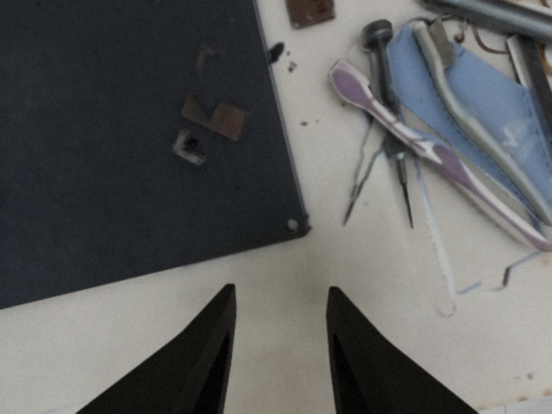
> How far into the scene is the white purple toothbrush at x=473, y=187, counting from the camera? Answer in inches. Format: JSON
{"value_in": 7.5}
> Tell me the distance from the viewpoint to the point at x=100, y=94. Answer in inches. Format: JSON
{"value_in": 7.5}
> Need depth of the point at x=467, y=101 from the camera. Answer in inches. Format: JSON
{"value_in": 7.9}
